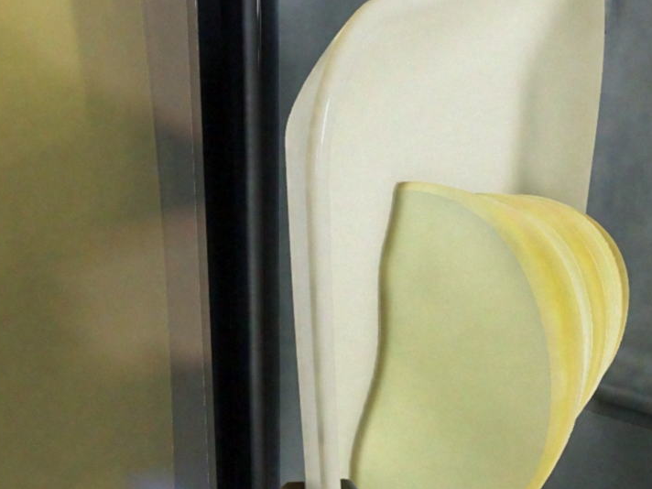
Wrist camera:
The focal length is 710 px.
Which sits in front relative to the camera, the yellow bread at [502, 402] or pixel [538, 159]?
The yellow bread at [502, 402]

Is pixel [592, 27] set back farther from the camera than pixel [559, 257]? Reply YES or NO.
YES

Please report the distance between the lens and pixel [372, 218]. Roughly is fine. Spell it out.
Four inches

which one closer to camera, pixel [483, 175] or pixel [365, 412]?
Pixel [365, 412]

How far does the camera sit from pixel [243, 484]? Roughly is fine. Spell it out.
Nine inches

